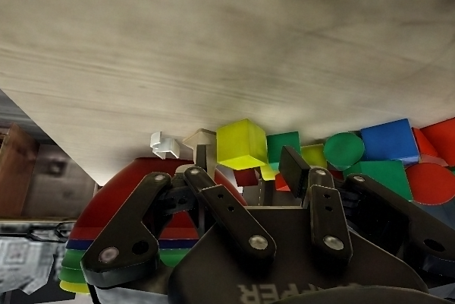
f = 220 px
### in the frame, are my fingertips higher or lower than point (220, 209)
higher

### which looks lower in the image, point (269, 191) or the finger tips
point (269, 191)

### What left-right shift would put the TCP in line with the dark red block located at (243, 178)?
right 2.4 cm

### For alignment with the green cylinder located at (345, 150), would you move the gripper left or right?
right

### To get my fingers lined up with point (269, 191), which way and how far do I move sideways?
right 6.1 cm

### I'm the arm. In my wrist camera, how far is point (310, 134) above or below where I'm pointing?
up 0.7 cm

